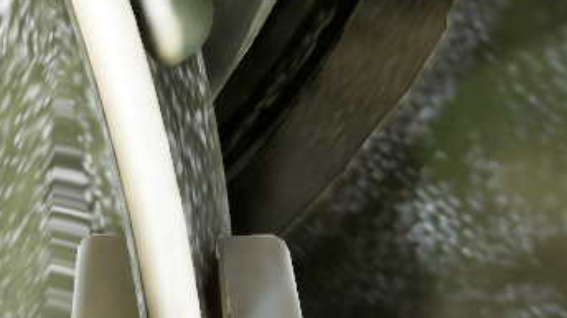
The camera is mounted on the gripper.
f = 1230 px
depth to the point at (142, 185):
0.089 metres
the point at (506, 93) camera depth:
0.139 metres
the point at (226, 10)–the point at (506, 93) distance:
0.032 metres
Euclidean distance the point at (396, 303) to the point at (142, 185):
0.070 metres
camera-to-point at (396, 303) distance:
0.153 metres
